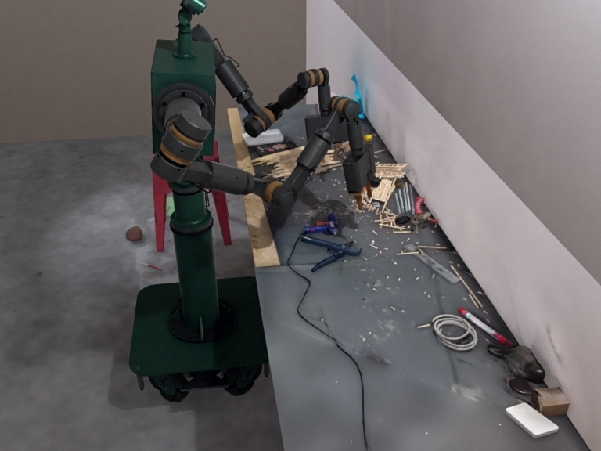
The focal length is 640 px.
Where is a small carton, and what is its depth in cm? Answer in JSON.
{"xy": [546, 404], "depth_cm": 137.9}
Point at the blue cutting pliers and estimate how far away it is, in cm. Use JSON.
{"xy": [338, 247], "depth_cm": 193.1}
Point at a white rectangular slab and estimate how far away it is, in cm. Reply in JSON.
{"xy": [524, 416], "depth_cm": 138.2}
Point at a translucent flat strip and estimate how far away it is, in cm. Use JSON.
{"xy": [432, 261], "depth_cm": 189.2}
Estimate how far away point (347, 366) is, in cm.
152.7
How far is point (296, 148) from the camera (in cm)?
254.6
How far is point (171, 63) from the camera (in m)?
1.77
